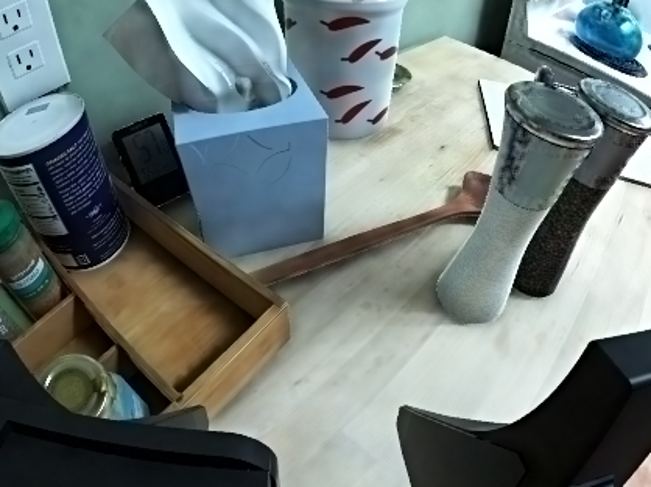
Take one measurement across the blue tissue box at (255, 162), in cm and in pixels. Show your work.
Physical size ≈ 10.8 cm
Edges: (186, 182), (326, 142)
Size in the image = √((326 - 186)² + (182 - 142)²) = 146 px
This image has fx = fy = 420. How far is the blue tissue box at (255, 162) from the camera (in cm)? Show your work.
Depth = focal length · physical size / size in the image = 420 · 10.8 / 146 = 31.1 cm
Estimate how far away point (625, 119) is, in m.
0.202
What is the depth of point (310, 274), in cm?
35.8
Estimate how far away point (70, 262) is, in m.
0.334
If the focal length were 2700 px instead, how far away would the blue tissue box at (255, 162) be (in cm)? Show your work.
Depth = focal length · physical size / size in the image = 2700 · 10.8 / 146 = 199.7 cm
